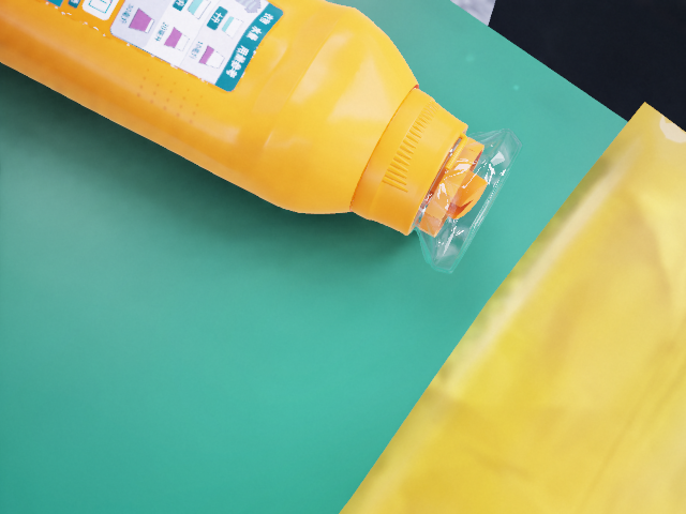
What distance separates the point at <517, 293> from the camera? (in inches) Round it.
~18 inches
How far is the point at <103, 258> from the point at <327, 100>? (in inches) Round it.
~5 inches
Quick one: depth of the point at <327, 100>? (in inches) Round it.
~16 inches
